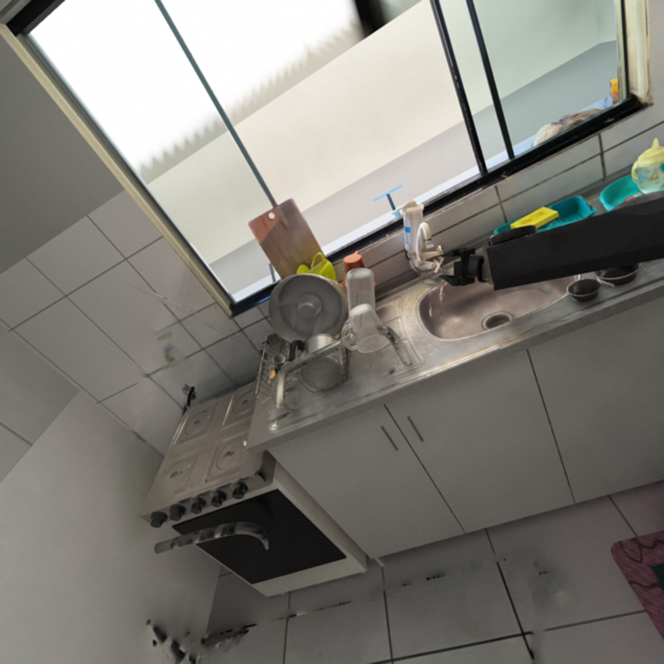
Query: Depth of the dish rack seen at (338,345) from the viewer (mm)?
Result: 940 mm
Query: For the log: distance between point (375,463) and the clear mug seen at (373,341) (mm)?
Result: 438 mm
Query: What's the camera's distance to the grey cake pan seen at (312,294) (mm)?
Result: 1161 mm
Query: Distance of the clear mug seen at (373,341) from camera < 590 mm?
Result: no
